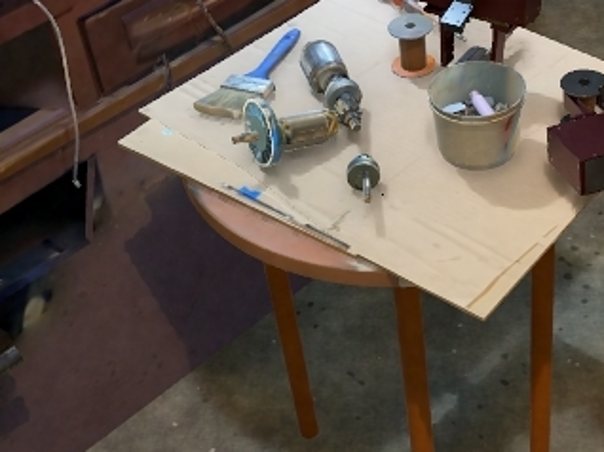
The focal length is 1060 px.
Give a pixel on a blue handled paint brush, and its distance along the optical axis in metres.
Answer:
[219,103], 1.373 metres

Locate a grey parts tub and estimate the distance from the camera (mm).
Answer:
[490,147], 1200 mm

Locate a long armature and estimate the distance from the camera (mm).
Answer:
[325, 63], 1348 mm

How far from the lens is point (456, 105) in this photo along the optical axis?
126.0 centimetres

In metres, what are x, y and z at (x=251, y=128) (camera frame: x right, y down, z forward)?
(-0.060, -0.118, 1.277)

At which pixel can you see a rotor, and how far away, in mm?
(299,128), 1267 mm

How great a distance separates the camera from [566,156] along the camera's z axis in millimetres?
1115

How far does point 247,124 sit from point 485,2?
1.052 feet

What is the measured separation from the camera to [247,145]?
129.9cm

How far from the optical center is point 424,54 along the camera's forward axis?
137.9 cm

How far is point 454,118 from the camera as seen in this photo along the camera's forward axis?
3.865 ft

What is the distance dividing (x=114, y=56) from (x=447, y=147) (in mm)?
555

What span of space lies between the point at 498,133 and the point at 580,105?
0.339 ft

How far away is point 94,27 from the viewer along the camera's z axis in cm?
148.3

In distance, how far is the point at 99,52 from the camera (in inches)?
59.34

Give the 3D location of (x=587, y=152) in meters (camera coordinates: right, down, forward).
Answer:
(0.298, -0.076, 1.094)

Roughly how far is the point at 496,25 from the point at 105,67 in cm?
58.0

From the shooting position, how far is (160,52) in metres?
1.580
